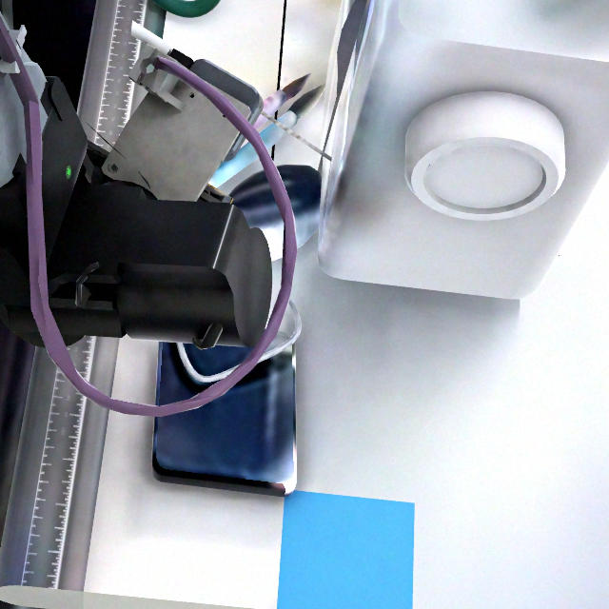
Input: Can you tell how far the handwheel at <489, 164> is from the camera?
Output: 68.7cm
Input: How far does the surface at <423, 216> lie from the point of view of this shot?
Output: 76.9cm
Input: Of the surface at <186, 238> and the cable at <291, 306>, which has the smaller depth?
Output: the surface at <186, 238>
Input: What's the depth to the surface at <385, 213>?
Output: 76.9cm
